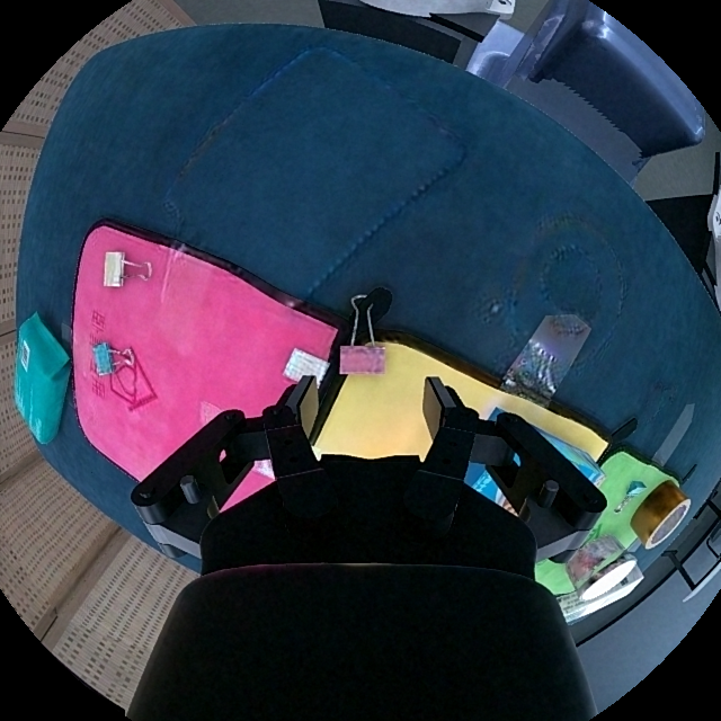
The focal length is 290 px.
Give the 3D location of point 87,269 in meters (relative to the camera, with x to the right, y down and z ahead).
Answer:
(-0.281, -0.093, 0.199)

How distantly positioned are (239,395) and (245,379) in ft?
0.056

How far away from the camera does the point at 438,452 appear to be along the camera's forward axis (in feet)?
0.258

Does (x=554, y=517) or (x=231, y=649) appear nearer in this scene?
(x=231, y=649)

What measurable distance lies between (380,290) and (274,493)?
0.155 m

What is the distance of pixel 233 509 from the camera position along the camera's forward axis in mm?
63

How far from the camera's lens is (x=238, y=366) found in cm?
21.9

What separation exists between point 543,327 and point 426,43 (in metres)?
0.279

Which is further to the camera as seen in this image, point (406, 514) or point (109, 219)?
point (109, 219)

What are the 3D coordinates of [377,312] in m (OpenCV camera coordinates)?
(0.012, -0.033, 0.201)

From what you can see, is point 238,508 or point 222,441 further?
point 222,441

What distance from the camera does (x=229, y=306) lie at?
0.673 feet

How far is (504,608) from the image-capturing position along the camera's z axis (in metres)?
0.021

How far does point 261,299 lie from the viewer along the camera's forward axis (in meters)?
0.202

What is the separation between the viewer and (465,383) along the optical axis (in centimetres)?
21.3

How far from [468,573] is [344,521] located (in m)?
0.041

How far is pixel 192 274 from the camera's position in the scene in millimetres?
198
